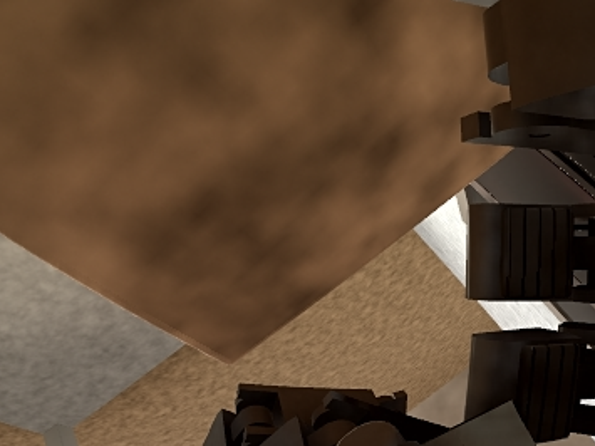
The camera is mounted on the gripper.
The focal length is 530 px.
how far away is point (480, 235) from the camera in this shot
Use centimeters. approx. 11.7 cm
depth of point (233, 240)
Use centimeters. approx. 19.8 cm
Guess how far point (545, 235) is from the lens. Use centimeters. approx. 11.1 cm
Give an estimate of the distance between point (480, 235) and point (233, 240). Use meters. approx. 0.105 m
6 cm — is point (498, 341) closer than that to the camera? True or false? false
